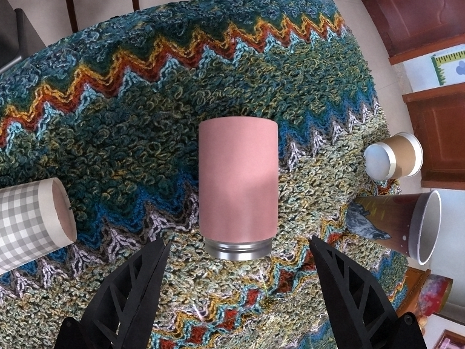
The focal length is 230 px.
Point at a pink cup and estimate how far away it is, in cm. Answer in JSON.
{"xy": [249, 205], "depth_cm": 15.7}
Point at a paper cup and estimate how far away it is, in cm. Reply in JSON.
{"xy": [397, 164], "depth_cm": 25.4}
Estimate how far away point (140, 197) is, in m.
0.19
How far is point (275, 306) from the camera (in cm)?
24.5
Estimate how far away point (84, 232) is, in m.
0.17
